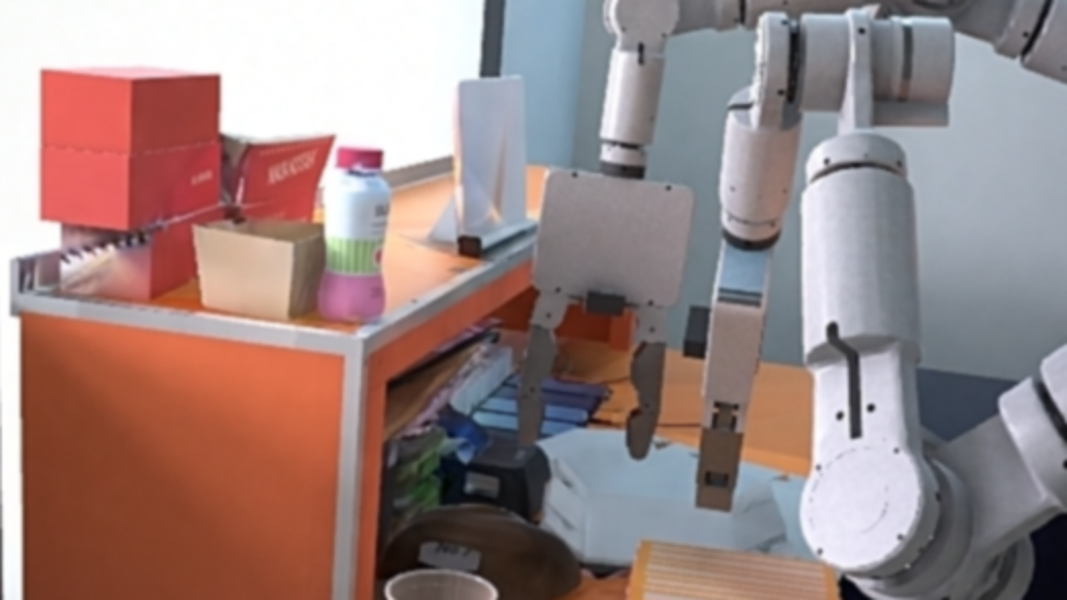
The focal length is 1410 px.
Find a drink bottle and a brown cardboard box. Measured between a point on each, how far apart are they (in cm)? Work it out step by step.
Drink bottle: pixel (366, 296), depth ≈ 114.7 cm
Brown cardboard box: pixel (266, 282), depth ≈ 113.7 cm
Gap across the image ≈ 8.0 cm
Depth gap = 114.7 − 113.7 = 1.0 cm
Distance = √(gap across the image² + depth gap²) = √(8.0² + 1.0²) = 8.1 cm
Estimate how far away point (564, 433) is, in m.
1.946
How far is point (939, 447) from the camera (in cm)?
87.7
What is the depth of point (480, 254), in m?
1.508
